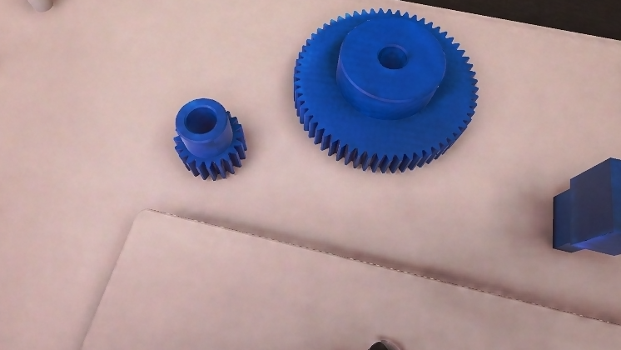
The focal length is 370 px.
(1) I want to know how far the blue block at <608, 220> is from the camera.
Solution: 0.097 m
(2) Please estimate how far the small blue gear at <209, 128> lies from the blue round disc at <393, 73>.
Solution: 0.061 m
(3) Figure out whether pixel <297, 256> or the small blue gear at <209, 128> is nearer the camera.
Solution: pixel <297, 256>
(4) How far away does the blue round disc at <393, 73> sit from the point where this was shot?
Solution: 0.117 m
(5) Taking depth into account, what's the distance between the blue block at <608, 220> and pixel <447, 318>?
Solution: 0.047 m
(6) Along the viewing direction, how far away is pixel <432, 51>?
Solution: 0.121 m
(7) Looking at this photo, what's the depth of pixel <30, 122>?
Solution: 0.128 m
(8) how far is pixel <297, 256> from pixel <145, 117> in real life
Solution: 0.076 m
